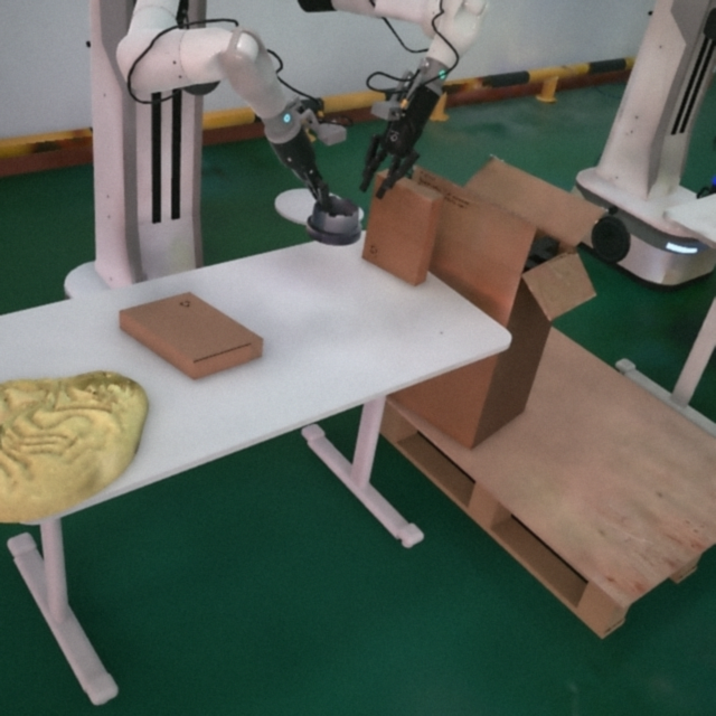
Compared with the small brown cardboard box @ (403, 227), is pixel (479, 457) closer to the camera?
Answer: No.
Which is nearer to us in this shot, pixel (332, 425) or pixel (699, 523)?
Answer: Pixel (699, 523).
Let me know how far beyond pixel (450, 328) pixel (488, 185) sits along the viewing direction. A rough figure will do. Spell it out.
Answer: Forty-eight centimetres.
